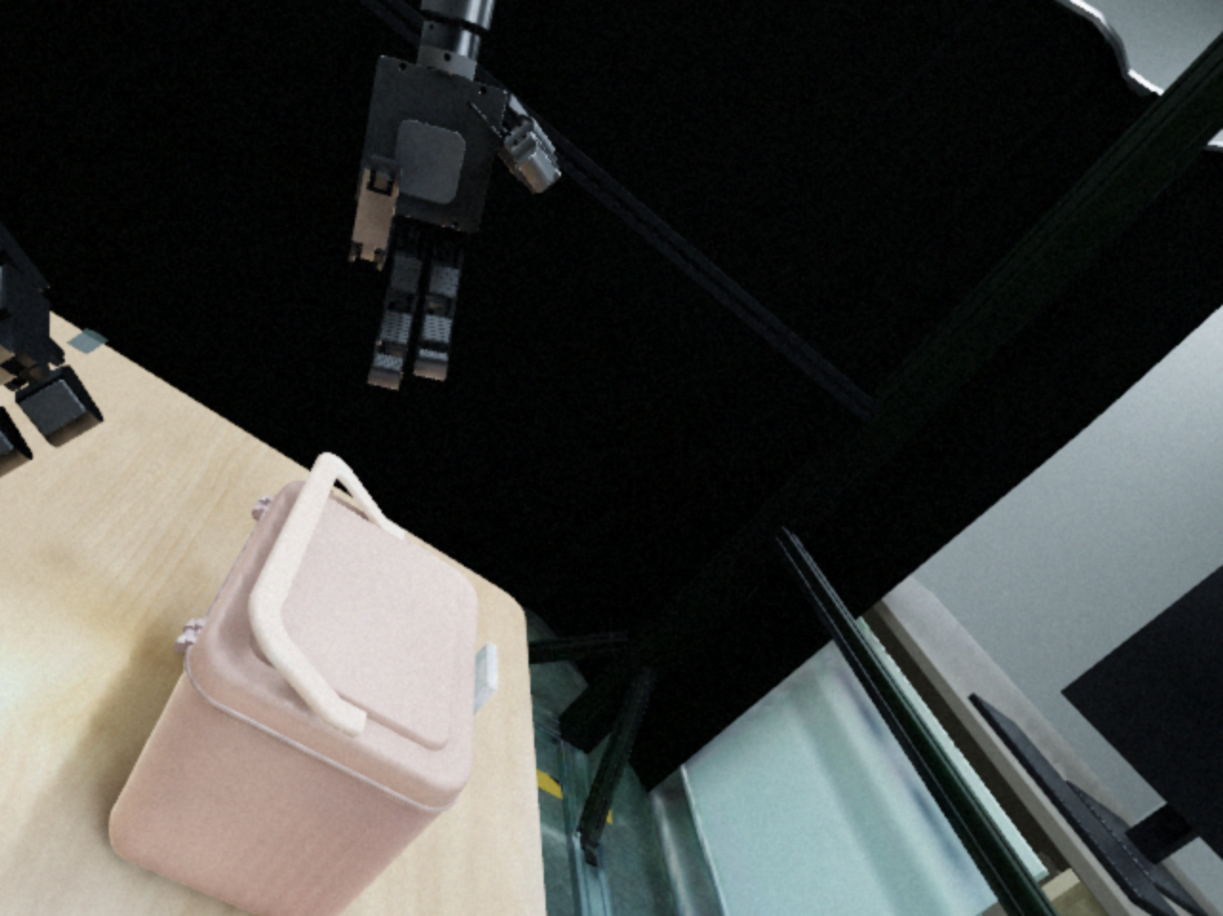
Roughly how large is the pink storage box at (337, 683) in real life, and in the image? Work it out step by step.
Actual span ≈ 23.8 cm
Opposite edges: (213, 896), (418, 545)
Span in pixels = √((418 - 213)² + (896 - 545)²) = 406 px
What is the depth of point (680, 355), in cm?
180.3
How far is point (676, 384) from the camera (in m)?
1.838
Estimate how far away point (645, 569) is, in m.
2.089
